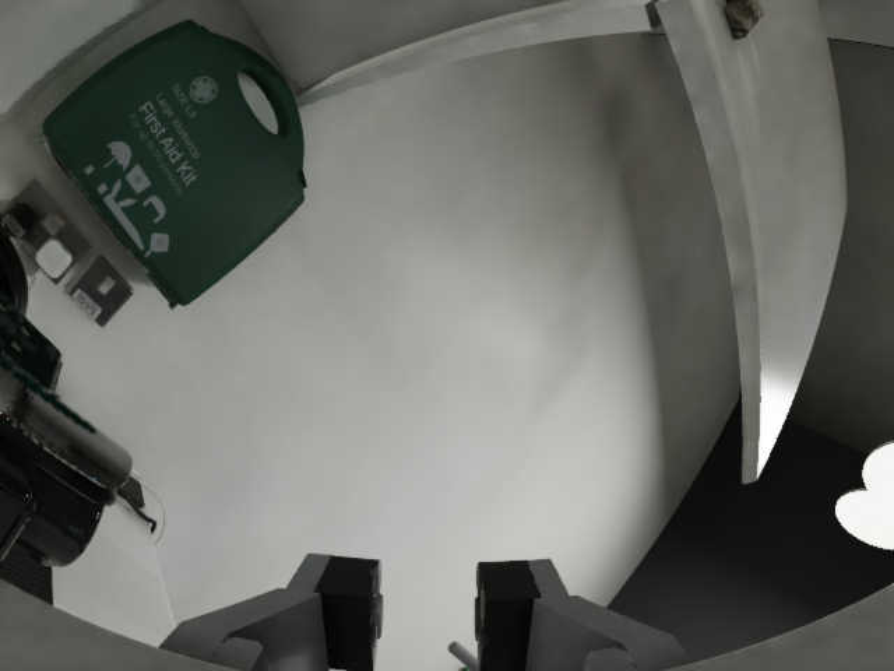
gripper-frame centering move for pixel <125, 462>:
Left: 15.9 centimetres, then down: 1.2 centimetres.
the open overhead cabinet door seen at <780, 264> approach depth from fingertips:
26.8 centimetres.
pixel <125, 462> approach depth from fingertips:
10.2 centimetres.
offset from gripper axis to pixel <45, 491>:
Left: 18.0 centimetres, then down: 1.9 centimetres.
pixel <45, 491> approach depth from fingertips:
5.8 centimetres.
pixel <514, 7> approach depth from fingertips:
20.6 centimetres.
